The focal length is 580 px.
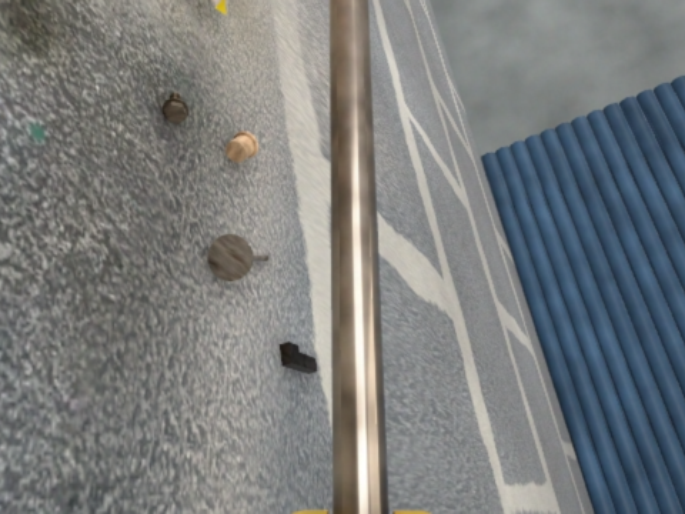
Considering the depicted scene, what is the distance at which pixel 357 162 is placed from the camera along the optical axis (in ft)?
0.356

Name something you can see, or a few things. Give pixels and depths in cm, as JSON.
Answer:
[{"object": "beige plug", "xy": [241, 149], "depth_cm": 49.4}, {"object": "long metal rod", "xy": [361, 333], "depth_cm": 9.6}, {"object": "dark block", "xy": [287, 360], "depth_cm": 46.6}, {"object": "steel engine valve", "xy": [229, 260], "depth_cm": 41.7}]

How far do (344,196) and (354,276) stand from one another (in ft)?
0.052

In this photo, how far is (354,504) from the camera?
3.39 inches

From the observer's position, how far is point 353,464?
88mm

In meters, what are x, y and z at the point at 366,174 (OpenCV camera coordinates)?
(0.004, -0.015, 0.108)

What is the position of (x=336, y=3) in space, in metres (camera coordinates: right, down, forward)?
(-0.001, -0.055, 0.125)

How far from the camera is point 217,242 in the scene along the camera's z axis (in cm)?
41.8

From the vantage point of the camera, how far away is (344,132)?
0.111 m

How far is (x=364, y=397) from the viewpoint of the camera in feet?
0.302

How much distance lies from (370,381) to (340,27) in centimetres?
7.4

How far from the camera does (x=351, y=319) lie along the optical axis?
9.7 centimetres

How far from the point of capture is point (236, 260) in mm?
416

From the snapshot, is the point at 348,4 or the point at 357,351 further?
the point at 348,4

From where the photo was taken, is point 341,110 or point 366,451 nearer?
point 366,451
